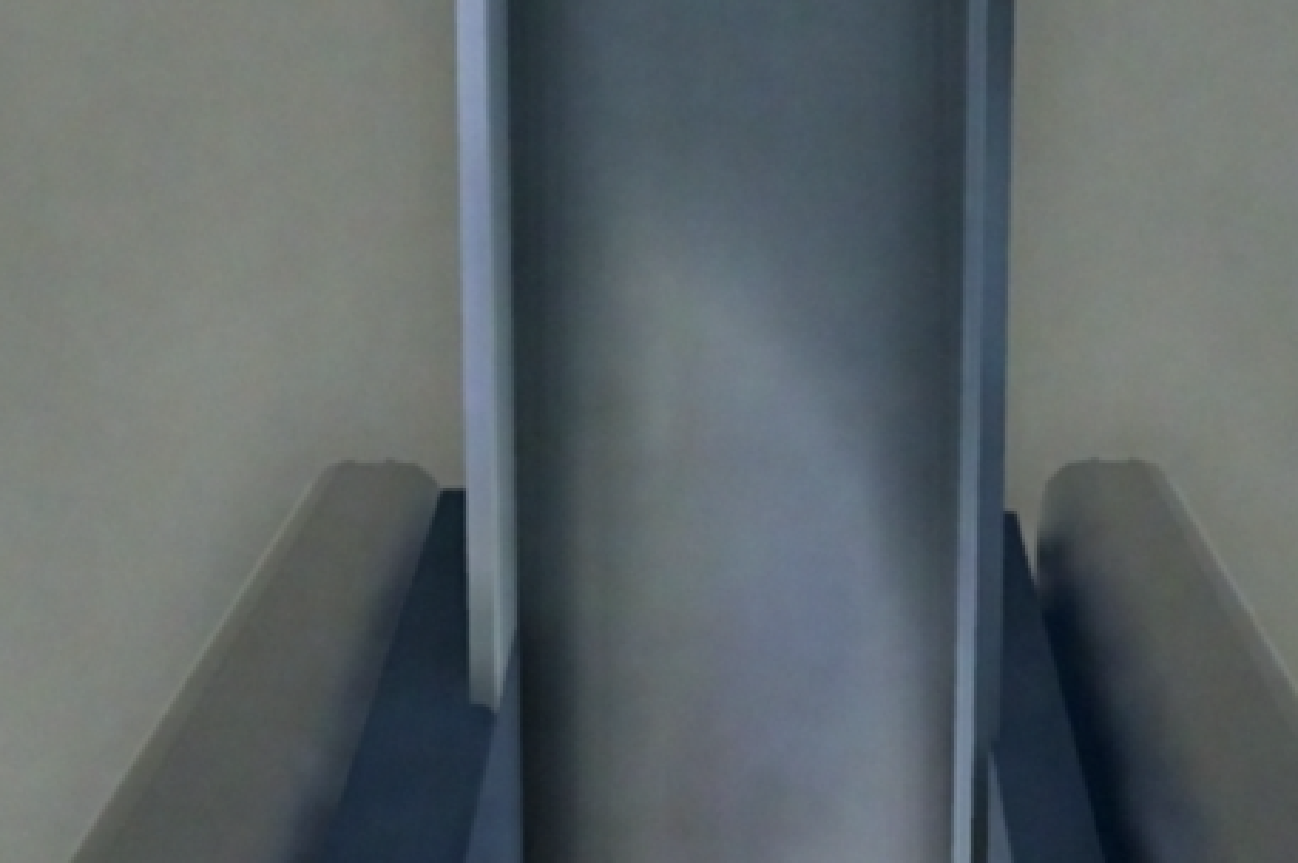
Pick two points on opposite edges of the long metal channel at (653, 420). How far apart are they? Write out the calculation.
Physical span ≈ 1.3 cm
Edges: (465, 420), (1004, 420)
Span in the image = 1004 - 465 = 539 px
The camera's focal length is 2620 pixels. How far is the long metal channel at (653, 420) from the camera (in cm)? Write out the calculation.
Distance from the camera = focal length × physical span / span in the image = 2620 × 1.3 / 539 = 6.3 cm
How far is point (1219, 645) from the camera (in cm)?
6.4
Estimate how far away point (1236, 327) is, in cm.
11.5
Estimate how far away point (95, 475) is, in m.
0.12
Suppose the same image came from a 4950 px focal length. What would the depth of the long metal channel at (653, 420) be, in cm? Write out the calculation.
Distance from the camera = focal length × physical span / span in the image = 4950 × 1.3 / 539 = 11.9 cm
